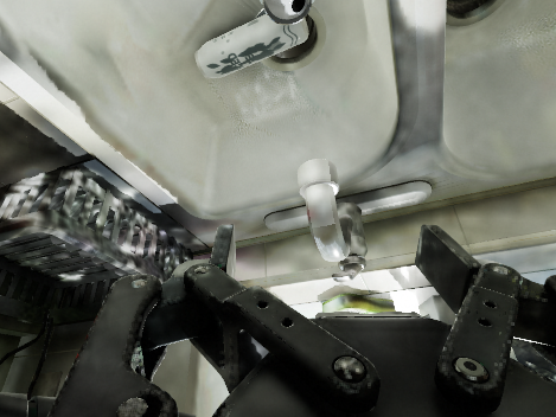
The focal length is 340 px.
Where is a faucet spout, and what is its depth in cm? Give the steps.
Pixel: (321, 222)
Endpoints: (312, 159), (341, 260)
Apparent size = √((341 - 312)² + (260 - 159)²) = 105 px
Actual size ≈ 8.1 cm
Distance from the camera = focal length · actual size / apparent size = 340 · 8.1 / 105 = 26.2 cm
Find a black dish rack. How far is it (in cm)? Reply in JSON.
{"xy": [97, 236], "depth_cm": 42.5}
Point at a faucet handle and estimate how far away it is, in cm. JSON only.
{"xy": [358, 264], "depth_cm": 45.8}
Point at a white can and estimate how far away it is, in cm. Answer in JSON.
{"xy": [263, 31], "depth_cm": 44.6}
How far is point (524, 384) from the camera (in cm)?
7.4
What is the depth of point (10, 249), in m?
0.612
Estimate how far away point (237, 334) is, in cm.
8.9
